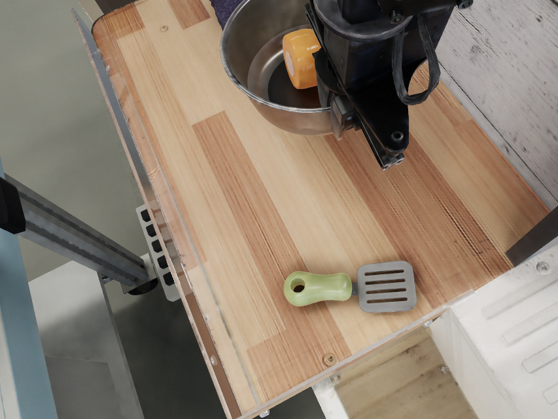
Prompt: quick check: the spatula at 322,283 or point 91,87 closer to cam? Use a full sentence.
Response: Looking at the spatula at 322,283 and point 91,87, what sits nearer the lens is the spatula at 322,283.

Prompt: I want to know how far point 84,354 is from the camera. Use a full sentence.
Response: Point 84,354 has a depth from the camera of 63.8 centimetres.

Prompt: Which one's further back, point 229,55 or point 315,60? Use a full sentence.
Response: Of point 229,55 and point 315,60, the one farther from the camera is point 229,55.

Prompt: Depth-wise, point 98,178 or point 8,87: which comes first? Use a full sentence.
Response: Out of point 98,178 and point 8,87, closest to the camera is point 98,178.

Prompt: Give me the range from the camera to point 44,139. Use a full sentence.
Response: Along the camera's viewing axis, point 44,139 is 106.6 centimetres out.

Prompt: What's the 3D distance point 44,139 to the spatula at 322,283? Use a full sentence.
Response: Point 44,139 and the spatula at 322,283 are 102.2 centimetres apart.

